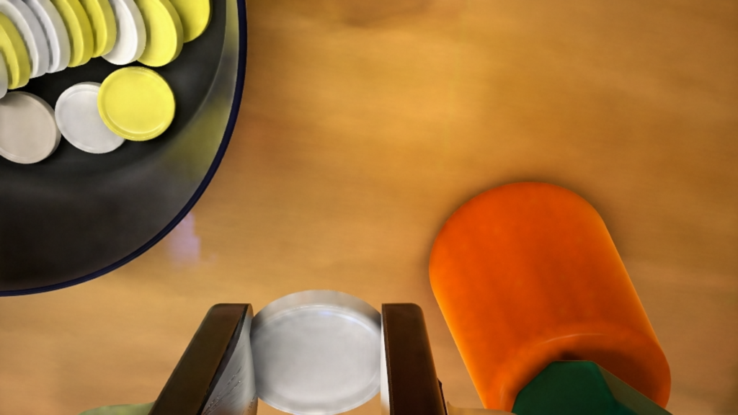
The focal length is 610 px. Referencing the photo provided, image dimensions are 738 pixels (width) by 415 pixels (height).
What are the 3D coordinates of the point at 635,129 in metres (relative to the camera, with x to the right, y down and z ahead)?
(0.103, -0.030, 0.238)

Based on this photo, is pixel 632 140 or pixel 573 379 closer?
pixel 573 379

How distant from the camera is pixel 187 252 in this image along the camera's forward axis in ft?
0.850

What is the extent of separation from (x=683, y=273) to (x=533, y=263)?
10.3cm

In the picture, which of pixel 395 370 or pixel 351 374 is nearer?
pixel 395 370

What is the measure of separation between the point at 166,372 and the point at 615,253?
204 millimetres

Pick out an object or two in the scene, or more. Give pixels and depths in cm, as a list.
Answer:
- yellow disc (129, 98): 21.9 cm
- white disc (341, 355): 10.5 cm

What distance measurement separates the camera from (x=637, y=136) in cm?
23.9

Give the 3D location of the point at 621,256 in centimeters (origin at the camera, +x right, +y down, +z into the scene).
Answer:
(10.8, 2.1, 26.2)

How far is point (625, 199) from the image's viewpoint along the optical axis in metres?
0.251

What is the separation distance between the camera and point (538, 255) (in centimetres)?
20.6

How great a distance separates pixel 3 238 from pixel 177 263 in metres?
0.070

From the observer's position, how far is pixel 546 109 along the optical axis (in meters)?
0.234

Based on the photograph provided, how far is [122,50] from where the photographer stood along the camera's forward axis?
0.208 meters

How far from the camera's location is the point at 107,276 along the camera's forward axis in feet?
0.865

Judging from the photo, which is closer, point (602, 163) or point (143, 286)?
point (602, 163)

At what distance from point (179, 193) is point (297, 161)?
6.2cm

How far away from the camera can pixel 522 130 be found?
0.238 m
